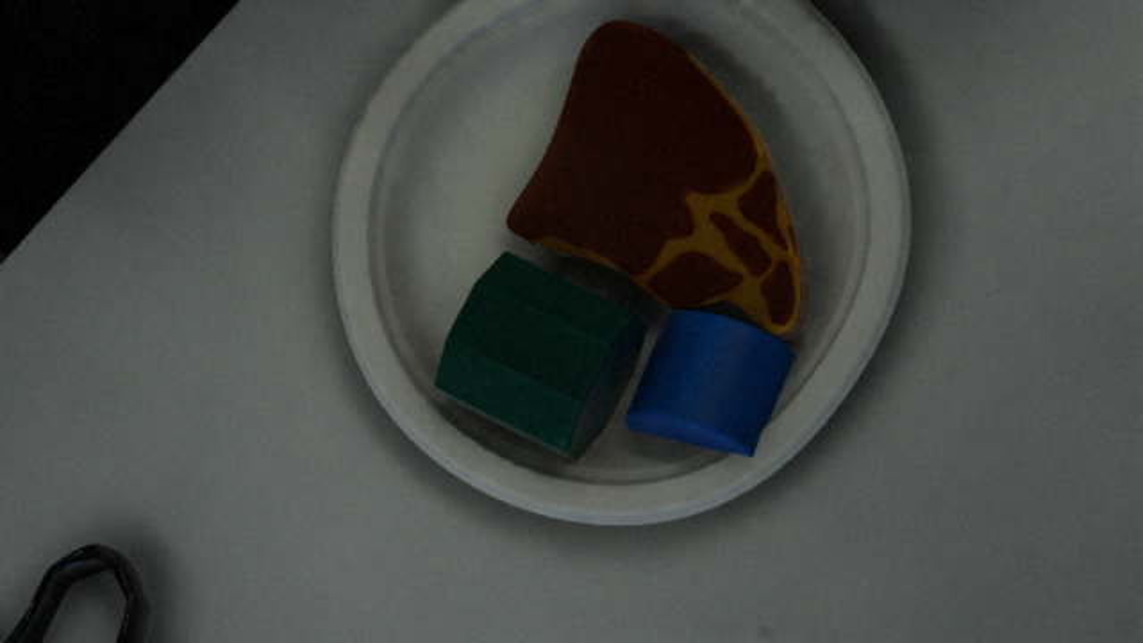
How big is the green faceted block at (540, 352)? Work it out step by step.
Actual size: about 4.1 cm
Edges: (504, 426), (575, 284)
Apparent size = sqrt((575 - 504)^2 + (426 - 284)^2) = 159 px
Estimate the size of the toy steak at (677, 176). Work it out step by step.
Actual size: about 7.1 cm
Edges: (559, 121), (799, 233)
Apparent size = sqrt((799 - 559)^2 + (233 - 121)^2) = 265 px
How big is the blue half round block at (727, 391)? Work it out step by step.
Actual size: about 3.5 cm
Edges: (648, 360), (773, 410)
Apparent size = sqrt((773 - 648)^2 + (410 - 360)^2) = 135 px
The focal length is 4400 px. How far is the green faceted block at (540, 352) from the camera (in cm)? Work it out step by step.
Depth = focal length * actual size / apparent size = 4400 * 4.1 / 159 = 113.5 cm
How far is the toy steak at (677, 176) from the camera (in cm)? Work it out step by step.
Depth = focal length * actual size / apparent size = 4400 * 7.1 / 265 = 117.9 cm
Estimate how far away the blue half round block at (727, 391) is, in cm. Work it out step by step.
Depth = focal length * actual size / apparent size = 4400 * 3.5 / 135 = 114.1 cm
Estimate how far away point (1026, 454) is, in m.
1.128
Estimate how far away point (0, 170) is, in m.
1.980
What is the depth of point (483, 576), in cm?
114.7
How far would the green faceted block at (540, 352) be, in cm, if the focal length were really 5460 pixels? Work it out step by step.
Depth = focal length * actual size / apparent size = 5460 * 4.1 / 159 = 140.8 cm
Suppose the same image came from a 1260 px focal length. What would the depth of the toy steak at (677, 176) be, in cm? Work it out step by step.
Depth = focal length * actual size / apparent size = 1260 * 7.1 / 265 = 33.8 cm
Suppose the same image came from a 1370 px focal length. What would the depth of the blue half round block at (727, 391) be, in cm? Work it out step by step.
Depth = focal length * actual size / apparent size = 1370 * 3.5 / 135 = 35.5 cm
